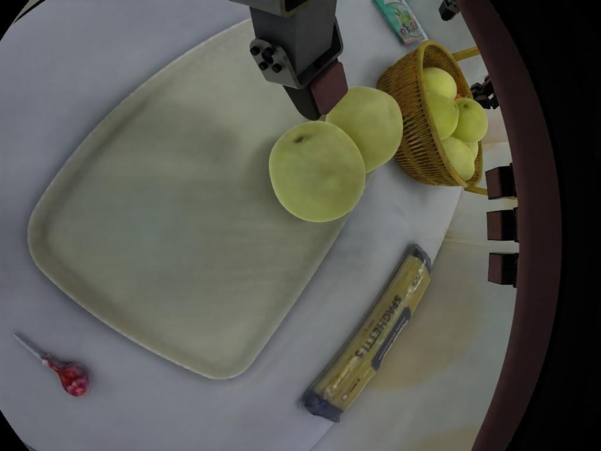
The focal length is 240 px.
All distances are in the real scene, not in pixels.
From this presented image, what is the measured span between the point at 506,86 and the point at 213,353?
0.742ft

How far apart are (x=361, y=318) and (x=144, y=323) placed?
24.3 cm

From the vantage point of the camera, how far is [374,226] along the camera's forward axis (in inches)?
11.40

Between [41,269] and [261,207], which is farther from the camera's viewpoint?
[261,207]

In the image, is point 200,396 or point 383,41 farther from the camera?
point 383,41

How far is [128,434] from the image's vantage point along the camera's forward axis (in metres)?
0.13

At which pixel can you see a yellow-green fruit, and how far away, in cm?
(314, 151), 14.9 cm

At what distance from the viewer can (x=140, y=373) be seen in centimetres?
14.6

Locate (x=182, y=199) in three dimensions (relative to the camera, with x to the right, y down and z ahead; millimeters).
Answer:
(-88, -19, 165)

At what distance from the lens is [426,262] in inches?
12.64

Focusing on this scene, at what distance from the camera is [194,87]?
0.16 m

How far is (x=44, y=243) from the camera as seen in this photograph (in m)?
0.10

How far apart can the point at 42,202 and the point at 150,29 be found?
0.17 meters

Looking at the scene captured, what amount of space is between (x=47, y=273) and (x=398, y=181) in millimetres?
390

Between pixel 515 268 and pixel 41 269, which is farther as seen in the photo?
pixel 515 268

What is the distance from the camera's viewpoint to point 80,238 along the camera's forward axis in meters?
0.12

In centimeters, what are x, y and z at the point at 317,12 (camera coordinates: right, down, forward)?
(0.6, -7.5, 6.2)

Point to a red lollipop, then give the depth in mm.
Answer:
(74, 376), 100 mm

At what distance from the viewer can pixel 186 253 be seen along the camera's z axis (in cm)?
16.9

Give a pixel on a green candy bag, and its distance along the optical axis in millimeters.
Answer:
[406,24], 316 millimeters

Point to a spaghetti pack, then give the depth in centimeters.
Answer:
(366,354), 25.5 centimeters
